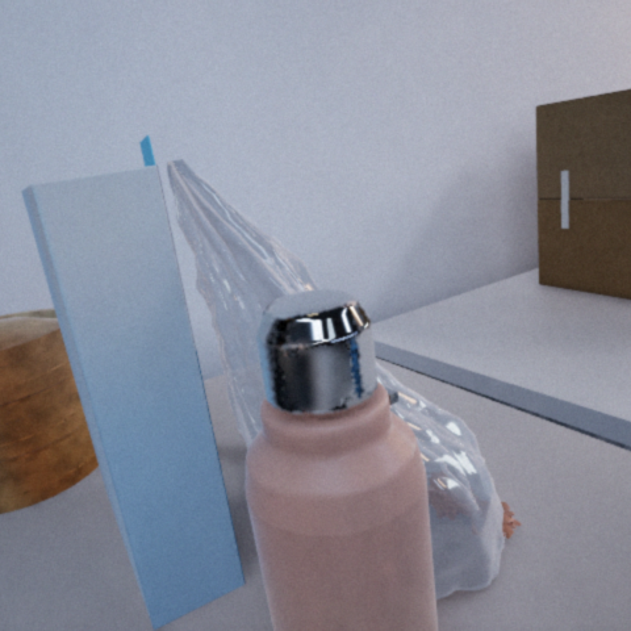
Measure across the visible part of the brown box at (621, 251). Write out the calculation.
Actual size ≈ 14.1 cm
Opposite edges: (621, 198), (621, 298)
Apparent size = 298 - 198 = 100 px
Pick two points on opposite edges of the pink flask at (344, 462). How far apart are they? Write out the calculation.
Actual size ≈ 7.6 cm
Opposite edges: (245, 470), (421, 456)
Apparent size = √((421 - 245)² + (470 - 456)²) = 177 px
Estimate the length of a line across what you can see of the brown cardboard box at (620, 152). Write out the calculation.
Actual size ≈ 13.9 cm
Opposite edges: (620, 90), (621, 198)
Apparent size = √((621 - 620)² + (198 - 90)²) = 108 px
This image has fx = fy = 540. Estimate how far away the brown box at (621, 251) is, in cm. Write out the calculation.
Distance from the camera = focal length × actual size / apparent size = 540 × 14.1 / 100 = 76.1 cm
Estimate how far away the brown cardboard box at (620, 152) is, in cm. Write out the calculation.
Distance from the camera = focal length × actual size / apparent size = 540 × 13.9 / 108 = 69.5 cm
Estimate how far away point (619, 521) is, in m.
0.361
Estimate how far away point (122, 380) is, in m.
0.293
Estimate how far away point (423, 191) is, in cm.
85.3
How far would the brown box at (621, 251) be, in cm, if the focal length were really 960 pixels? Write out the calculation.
Distance from the camera = focal length × actual size / apparent size = 960 × 14.1 / 100 = 135.4 cm
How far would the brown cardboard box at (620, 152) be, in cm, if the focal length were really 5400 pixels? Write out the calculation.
Distance from the camera = focal length × actual size / apparent size = 5400 × 13.9 / 108 = 695.0 cm
